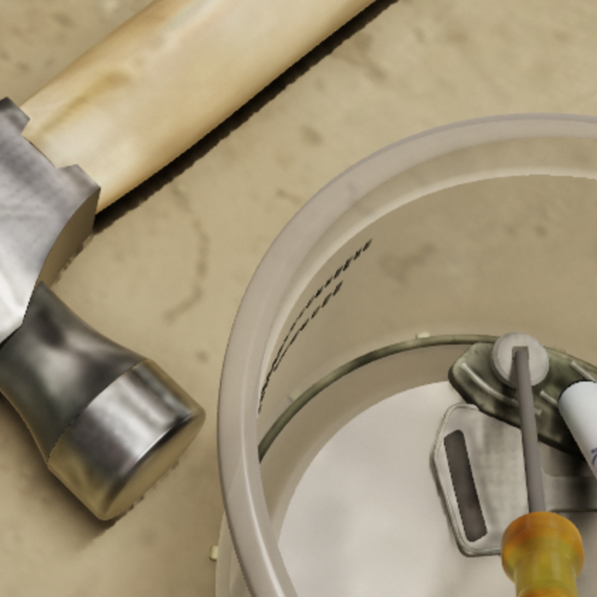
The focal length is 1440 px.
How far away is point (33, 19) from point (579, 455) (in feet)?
0.43

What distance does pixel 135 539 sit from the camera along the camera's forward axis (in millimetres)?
232

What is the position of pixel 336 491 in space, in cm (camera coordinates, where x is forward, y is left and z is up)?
(24.2, -0.6, -3.3)

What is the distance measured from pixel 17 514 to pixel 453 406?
0.08m

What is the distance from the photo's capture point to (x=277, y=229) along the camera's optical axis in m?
0.27

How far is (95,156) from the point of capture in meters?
0.24

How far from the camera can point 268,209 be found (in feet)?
0.88

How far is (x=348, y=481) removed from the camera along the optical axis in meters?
0.24

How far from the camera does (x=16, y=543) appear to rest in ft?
0.74

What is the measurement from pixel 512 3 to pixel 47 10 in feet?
0.32

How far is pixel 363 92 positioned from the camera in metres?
0.29

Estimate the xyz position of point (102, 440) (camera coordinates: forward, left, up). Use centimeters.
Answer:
(21.4, 2.9, -2.1)

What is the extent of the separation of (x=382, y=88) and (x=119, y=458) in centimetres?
10.7

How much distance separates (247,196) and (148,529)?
0.224 ft

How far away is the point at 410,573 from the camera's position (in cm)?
23.8

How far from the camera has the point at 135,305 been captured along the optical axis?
0.826 feet

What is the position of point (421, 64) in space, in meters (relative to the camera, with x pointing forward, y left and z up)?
(0.293, -0.025, 0.047)

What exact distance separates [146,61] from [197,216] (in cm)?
3.0
